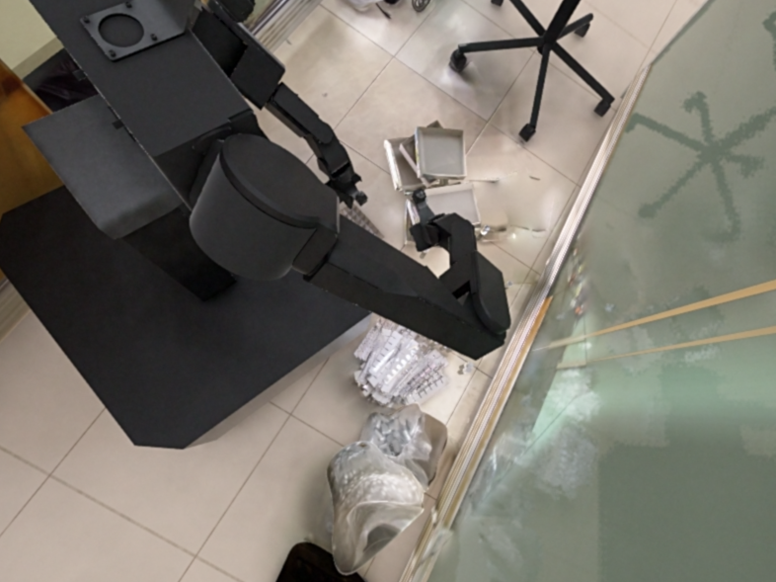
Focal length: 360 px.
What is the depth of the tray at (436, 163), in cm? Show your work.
Actual size ≈ 15.4 cm
Edge pixels: (440, 128), (440, 178)
Size in pixels = 178 − 128 = 50 px
Depth = focal length × actual size ÷ size in pixels = 360 × 15.4 ÷ 50 = 110.9 cm
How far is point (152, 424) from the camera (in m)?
0.722
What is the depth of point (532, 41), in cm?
127.4
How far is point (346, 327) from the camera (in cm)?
83.3
